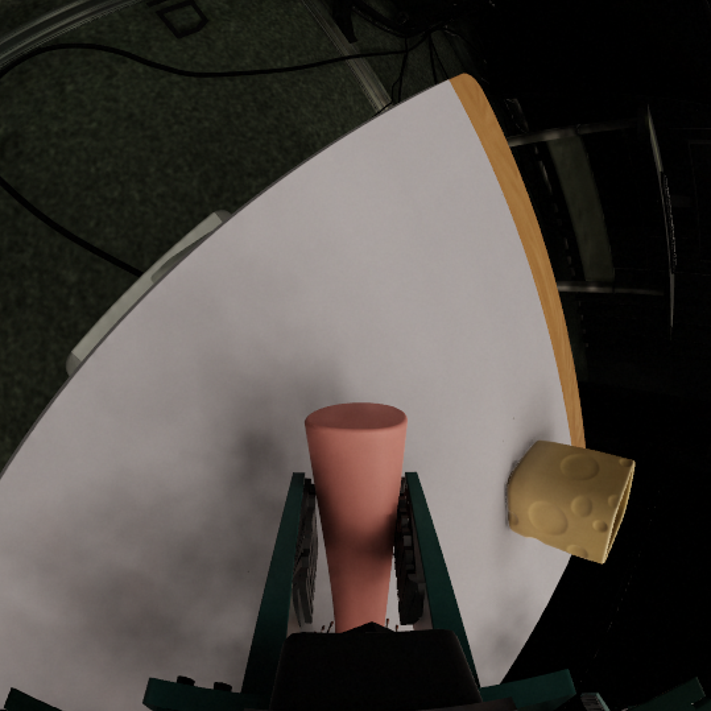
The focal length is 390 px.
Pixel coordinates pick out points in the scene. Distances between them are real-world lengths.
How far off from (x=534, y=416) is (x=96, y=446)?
1.217 ft

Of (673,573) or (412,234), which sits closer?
(412,234)

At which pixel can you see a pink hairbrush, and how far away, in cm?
(360, 565), 11.4 cm

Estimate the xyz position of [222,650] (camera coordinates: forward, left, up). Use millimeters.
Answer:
(148, 68, -148)

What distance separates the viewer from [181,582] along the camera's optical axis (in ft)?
0.45

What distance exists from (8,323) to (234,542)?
668 millimetres

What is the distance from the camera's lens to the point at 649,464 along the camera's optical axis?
1.43 m

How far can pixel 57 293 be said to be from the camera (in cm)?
55.3

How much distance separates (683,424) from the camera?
1328 mm

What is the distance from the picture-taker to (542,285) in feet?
1.31

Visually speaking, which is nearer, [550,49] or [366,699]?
[366,699]

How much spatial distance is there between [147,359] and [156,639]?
12.7 cm

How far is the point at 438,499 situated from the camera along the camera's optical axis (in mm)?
257

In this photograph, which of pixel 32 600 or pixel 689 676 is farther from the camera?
pixel 689 676

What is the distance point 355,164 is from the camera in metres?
0.19

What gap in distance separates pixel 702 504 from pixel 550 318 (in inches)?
64.48

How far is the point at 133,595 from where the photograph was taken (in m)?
0.12

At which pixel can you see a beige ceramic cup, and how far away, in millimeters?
(548, 482), 300 millimeters

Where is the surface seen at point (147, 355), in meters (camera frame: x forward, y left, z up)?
(0.127, 0.075, 0.002)
